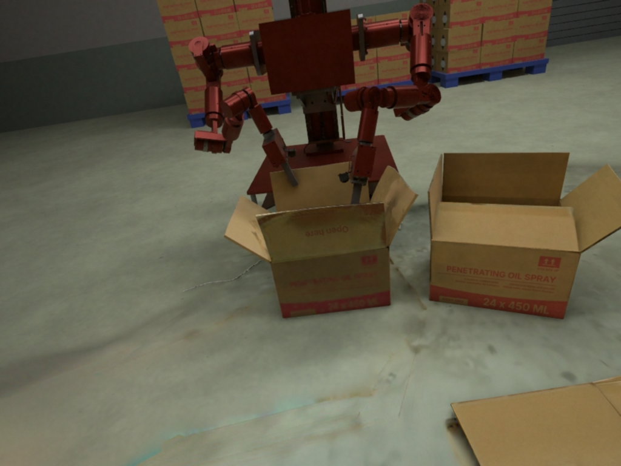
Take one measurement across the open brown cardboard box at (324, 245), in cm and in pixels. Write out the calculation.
Real size ≈ 48.0 cm
Endpoints: (315, 166), (332, 312)
Size in pixels = √((332 − 315)² + (312 − 166)²) = 147 px
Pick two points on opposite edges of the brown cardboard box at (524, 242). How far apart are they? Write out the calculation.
Real size ≈ 46.5 cm
Endpoints: (524, 152), (524, 313)
Size in pixels = 313 − 152 = 161 px
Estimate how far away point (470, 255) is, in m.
0.977
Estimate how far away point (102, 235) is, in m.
1.831
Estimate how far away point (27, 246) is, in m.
1.841
